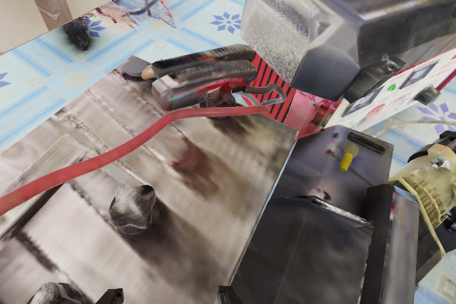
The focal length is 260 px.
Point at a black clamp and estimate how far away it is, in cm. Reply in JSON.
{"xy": [189, 73], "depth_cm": 15.1}
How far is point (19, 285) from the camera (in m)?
0.11
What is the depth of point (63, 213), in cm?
12.6
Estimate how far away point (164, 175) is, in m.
0.14
